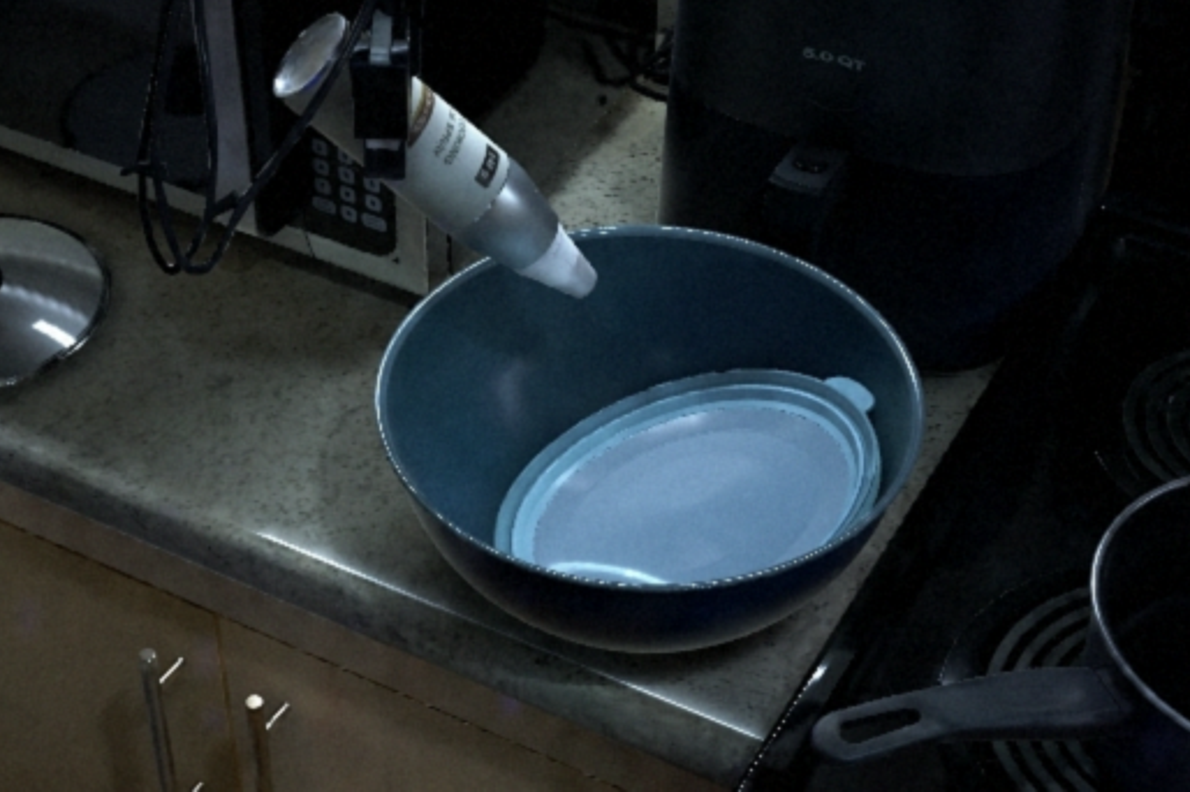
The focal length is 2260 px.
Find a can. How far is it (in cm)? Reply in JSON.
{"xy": [457, 184], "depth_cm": 115.6}
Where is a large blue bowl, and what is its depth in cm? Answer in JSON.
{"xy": [494, 339], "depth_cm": 133.2}
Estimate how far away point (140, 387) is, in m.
1.426
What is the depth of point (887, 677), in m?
1.166
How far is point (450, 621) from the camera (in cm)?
127.1
